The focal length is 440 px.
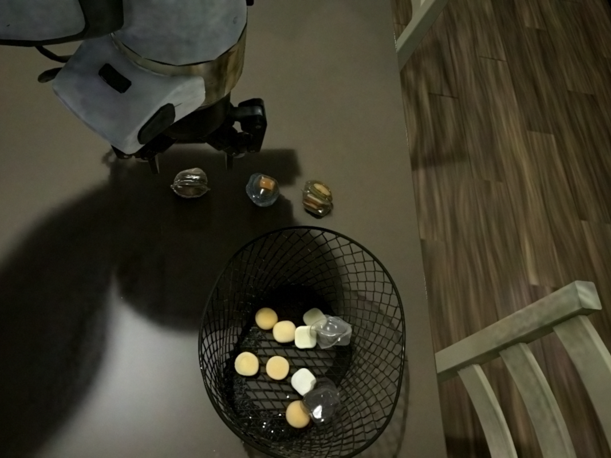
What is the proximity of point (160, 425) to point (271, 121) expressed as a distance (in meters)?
0.395

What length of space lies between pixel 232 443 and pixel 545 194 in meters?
1.865

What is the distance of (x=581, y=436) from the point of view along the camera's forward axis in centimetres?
143.6

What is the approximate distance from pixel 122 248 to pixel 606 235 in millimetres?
1987

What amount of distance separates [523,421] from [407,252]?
1.189m

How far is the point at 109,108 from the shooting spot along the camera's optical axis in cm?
27.2

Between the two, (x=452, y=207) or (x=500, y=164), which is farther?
(x=500, y=164)

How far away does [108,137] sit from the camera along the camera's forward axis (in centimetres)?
27.5

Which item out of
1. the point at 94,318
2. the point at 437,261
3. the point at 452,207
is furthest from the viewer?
the point at 452,207

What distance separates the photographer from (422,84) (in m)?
2.069

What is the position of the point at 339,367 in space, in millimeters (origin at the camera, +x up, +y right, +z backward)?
(-145, 36, -464)

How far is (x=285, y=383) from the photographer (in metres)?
0.445

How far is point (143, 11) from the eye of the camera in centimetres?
22.8

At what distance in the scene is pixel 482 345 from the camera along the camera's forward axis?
65.1 cm

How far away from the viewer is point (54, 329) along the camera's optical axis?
16.88 inches

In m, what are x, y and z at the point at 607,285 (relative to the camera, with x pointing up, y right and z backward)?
(-0.220, 1.163, -1.734)
